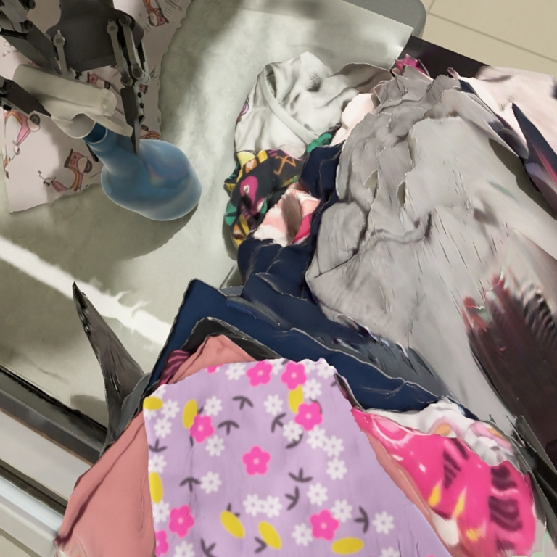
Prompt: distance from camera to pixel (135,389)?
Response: 48.6cm

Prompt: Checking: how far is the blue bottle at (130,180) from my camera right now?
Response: 54.6cm

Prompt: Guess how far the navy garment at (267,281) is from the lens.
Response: 47.6cm

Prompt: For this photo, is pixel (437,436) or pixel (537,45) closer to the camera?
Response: pixel (437,436)

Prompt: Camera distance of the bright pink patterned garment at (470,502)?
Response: 34.9cm

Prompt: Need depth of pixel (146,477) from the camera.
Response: 37.0cm

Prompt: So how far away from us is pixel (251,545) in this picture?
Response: 34.5cm

